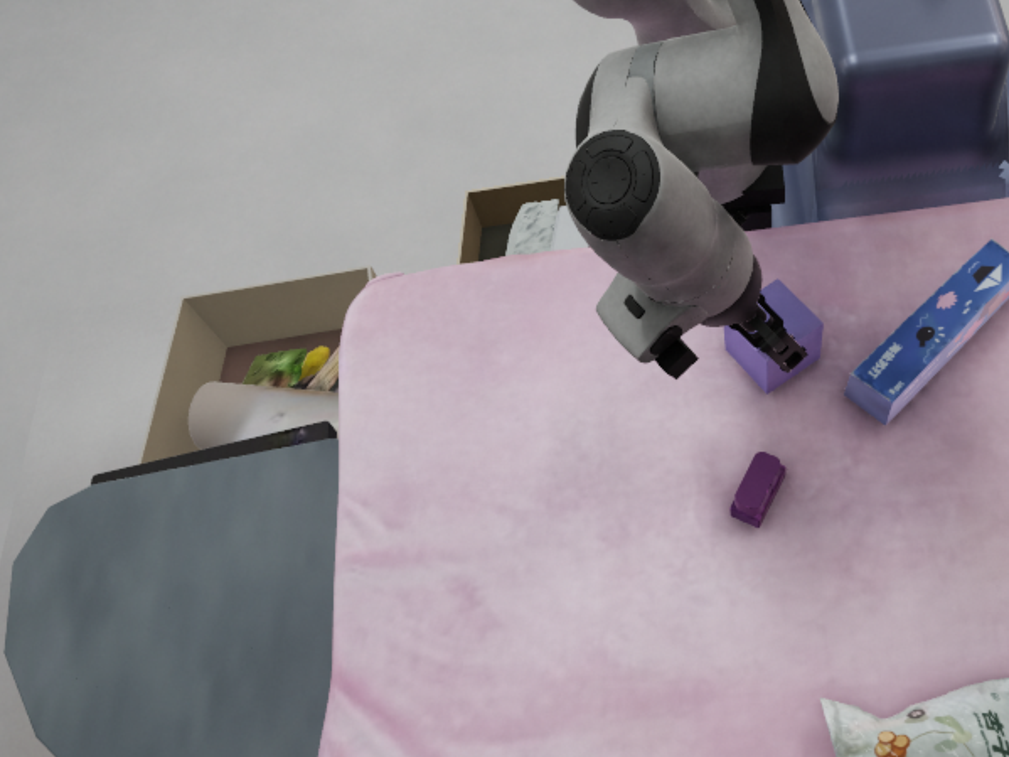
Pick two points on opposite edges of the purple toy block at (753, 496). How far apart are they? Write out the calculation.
True size ≈ 6.8 cm
Edges: (742, 520), (774, 456)
Size in the image = sqrt((774 - 742)^2 + (520 - 456)^2) = 72 px
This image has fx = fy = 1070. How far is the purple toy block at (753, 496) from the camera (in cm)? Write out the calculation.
Depth = focal length * true size / size in the image = 1070 * 6.8 / 72 = 101.1 cm
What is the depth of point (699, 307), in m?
0.815
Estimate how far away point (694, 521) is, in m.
1.032
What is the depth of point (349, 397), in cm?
115.0
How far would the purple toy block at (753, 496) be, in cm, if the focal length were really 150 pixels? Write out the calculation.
Depth = focal length * true size / size in the image = 150 * 6.8 / 72 = 14.2 cm
